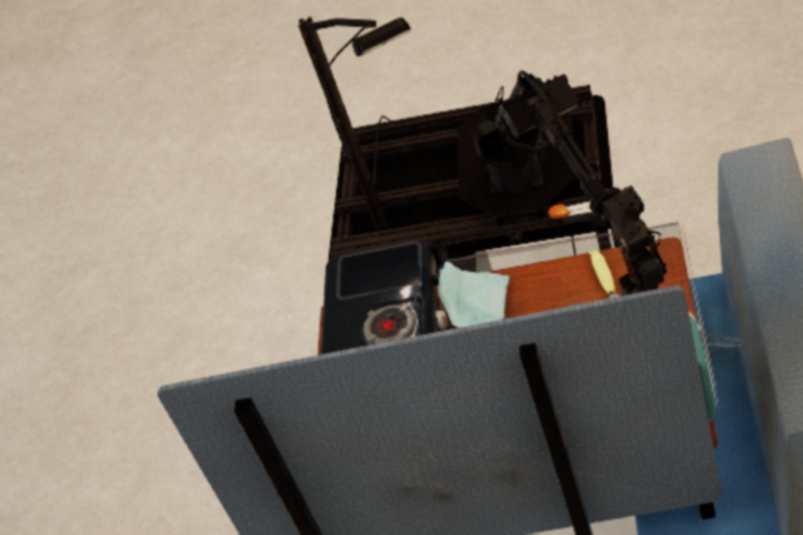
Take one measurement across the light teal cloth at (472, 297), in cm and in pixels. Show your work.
Physical size ≈ 10.5 cm
Edge pixels: (438, 292), (505, 303)
Size in the image = √((505 − 438)² + (303 − 292)²) = 68 px
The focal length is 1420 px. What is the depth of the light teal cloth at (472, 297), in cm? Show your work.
Depth = focal length × physical size / size in the image = 1420 × 10.5 / 68 = 219.3 cm
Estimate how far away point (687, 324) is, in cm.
175.3
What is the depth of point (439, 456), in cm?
190.8
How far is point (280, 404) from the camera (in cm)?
182.2
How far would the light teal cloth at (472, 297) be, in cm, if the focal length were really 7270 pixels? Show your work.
Depth = focal length × physical size / size in the image = 7270 × 10.5 / 68 = 1122.6 cm
